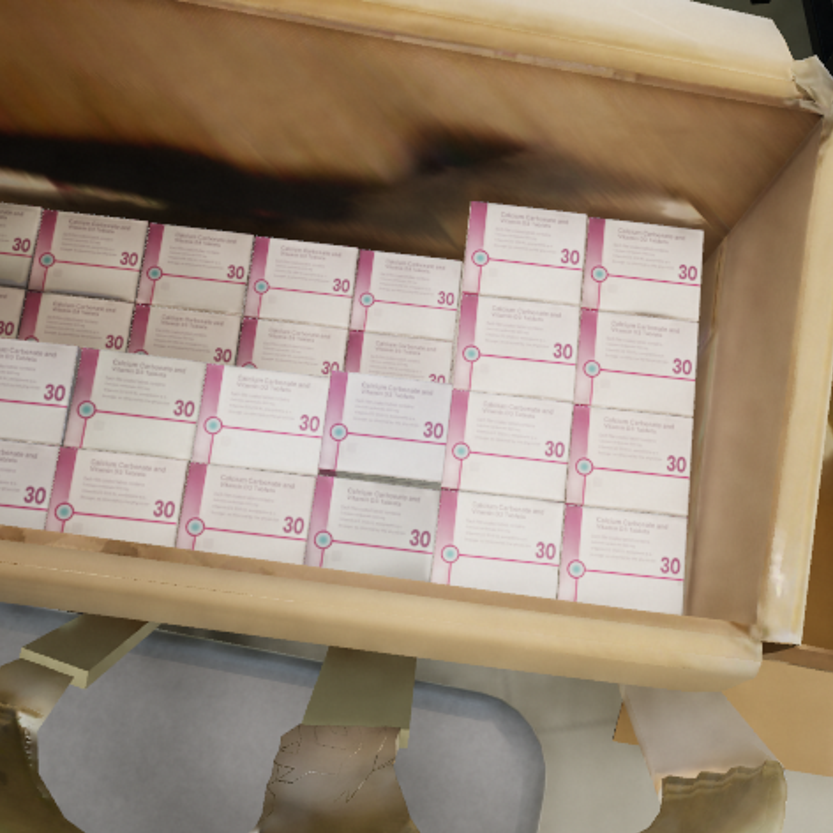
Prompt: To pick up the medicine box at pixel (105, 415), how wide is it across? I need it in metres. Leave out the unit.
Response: 0.062

